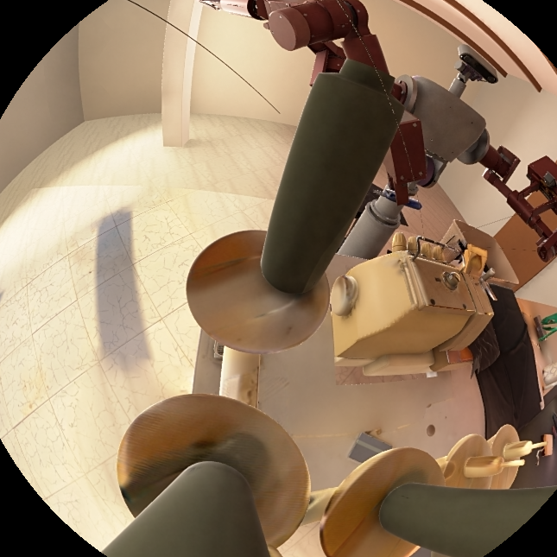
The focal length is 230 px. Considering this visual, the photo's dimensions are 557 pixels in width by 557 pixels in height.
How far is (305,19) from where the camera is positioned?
0.387 ft

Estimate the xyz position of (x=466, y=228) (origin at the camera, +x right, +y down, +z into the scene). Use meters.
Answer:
(0.957, -0.261, 0.886)

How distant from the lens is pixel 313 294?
0.20 meters

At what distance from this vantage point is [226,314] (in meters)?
0.17

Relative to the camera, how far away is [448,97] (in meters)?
0.36

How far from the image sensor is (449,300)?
0.26 metres

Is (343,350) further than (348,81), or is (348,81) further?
(343,350)

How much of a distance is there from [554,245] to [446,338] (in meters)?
0.68

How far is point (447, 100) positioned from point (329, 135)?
66.6 centimetres

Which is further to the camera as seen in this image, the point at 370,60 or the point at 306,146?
the point at 370,60

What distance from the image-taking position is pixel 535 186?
9.76 inches

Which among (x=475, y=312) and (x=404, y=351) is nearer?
(x=475, y=312)

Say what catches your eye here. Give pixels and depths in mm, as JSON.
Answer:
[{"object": "dark green thread cone", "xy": [313, 205], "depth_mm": 116}, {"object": "beige overlock sewing machine", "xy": [417, 293], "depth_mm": 260}, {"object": "cream oval knob", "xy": [341, 306], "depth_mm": 335}]

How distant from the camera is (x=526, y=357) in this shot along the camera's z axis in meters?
0.46

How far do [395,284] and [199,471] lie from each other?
0.975ft

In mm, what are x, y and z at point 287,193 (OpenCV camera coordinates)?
(5, -47, 122)

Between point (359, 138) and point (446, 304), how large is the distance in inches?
10.72

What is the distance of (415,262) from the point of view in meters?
0.28
